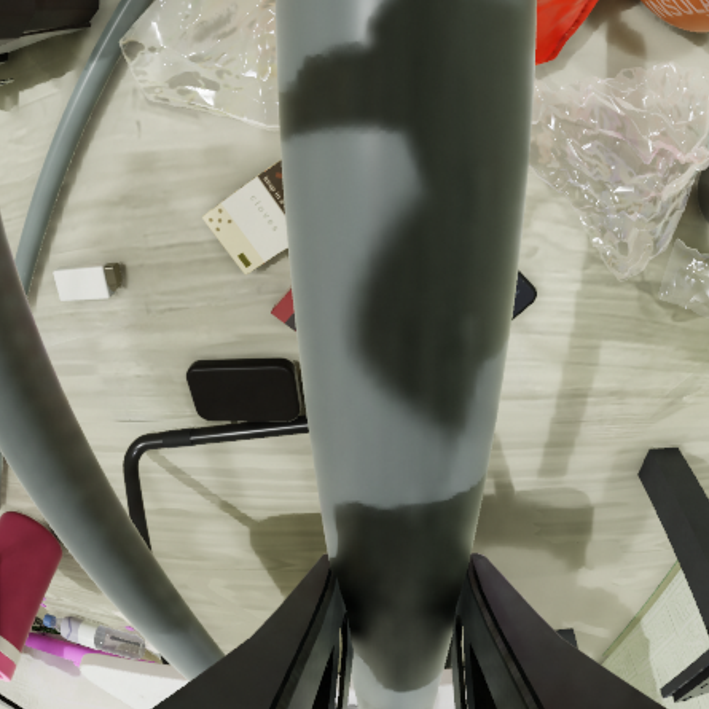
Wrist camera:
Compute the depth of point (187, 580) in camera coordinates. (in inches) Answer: about 25.1 in
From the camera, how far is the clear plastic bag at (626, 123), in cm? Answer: about 23.1 cm
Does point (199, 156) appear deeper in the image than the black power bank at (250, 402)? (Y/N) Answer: N
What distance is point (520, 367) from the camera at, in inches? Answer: about 15.9 in
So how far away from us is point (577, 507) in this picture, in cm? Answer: about 50.0 cm
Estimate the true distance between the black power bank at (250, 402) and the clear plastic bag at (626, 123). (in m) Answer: about 0.374 m
